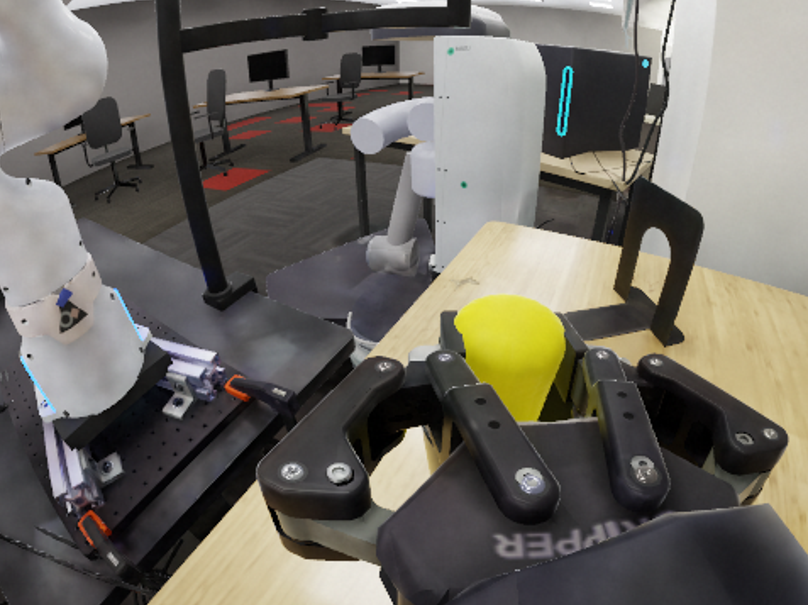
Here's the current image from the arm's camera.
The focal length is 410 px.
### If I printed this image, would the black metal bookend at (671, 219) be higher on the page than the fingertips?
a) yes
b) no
a) yes

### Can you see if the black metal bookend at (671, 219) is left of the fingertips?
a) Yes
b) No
b) No

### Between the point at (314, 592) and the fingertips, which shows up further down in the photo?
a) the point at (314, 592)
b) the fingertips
a) the point at (314, 592)

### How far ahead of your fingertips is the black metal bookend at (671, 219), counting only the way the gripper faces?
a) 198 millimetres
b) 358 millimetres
a) 198 millimetres

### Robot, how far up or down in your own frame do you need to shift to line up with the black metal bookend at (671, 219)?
up: 16 millimetres

